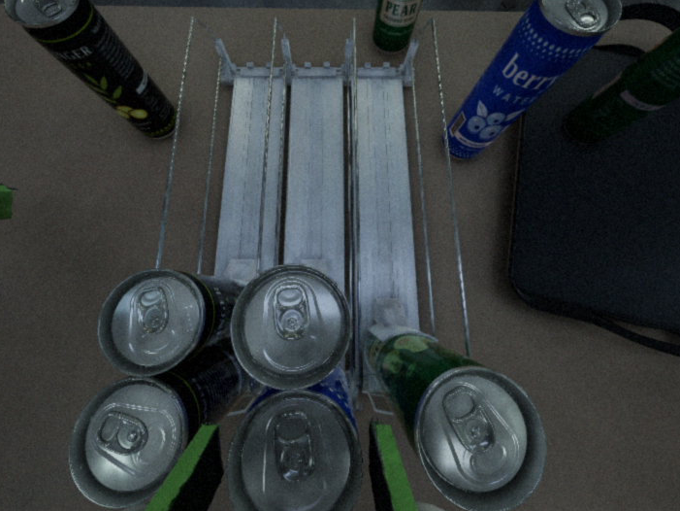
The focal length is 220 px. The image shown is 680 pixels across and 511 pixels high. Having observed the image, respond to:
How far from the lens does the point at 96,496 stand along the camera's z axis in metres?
0.09

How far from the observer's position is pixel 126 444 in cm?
9.4

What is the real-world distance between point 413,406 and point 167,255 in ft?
0.89

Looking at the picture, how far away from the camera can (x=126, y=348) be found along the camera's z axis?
4.03 inches

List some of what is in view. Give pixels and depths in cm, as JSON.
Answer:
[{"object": "black soda can", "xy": [88, 48], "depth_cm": 16.5}, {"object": "blue water can", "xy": [558, 45], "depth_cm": 15.4}, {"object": "green soda can", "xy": [648, 85], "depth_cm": 21.7}]

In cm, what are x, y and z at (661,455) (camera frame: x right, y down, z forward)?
(30.6, 19.1, 22.6)

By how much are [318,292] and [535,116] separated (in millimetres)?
375

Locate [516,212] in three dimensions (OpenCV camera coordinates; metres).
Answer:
(0.181, -0.045, 0.236)

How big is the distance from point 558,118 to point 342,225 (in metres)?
0.31

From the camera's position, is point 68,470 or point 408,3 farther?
point 408,3

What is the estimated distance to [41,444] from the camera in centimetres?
19.3

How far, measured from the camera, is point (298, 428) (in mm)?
87

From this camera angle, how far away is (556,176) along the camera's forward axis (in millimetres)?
275

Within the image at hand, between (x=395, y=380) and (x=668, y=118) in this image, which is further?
(x=668, y=118)

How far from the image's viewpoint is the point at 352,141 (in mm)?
262

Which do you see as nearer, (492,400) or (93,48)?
(492,400)

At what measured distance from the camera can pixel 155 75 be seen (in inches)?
10.89
